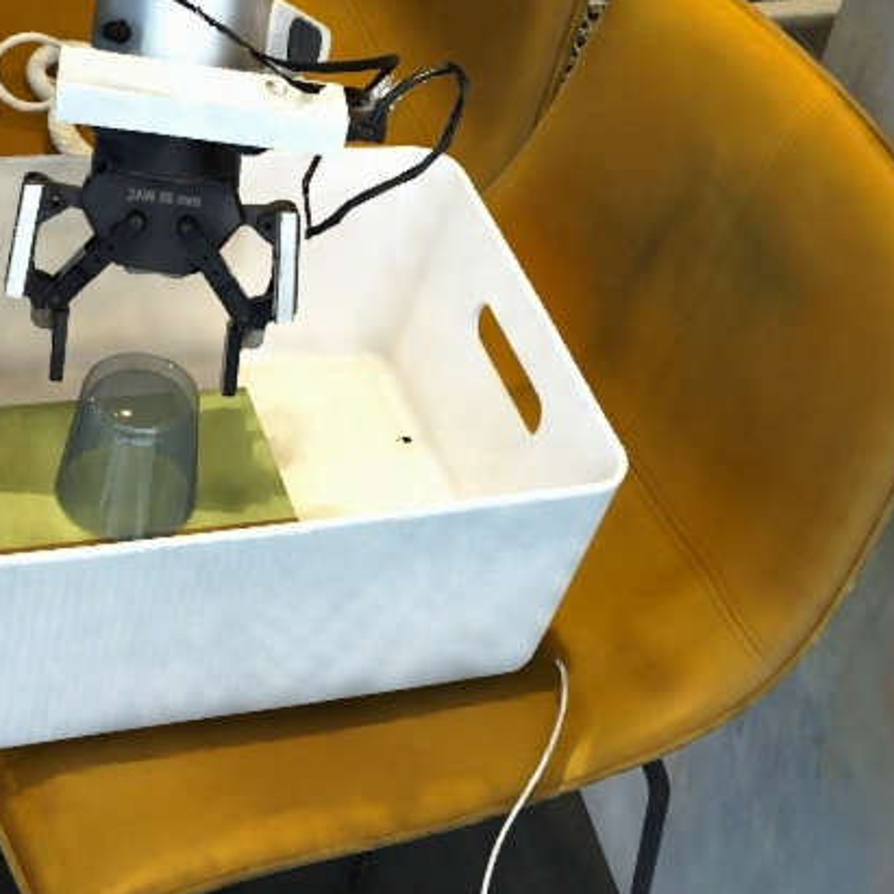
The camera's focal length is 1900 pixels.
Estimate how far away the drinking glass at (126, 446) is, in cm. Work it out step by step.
Actual span ≈ 6.9 cm
Opposite edges: (65, 445), (197, 448)
Span in the image = √((197 − 65)² + (448 − 445)²) = 132 px
Distance = focal length × actual span ÷ span in the image = 1900 × 6.9 ÷ 132 = 99.3 cm
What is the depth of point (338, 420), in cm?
117.7
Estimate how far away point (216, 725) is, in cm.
98.6
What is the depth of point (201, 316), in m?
1.164
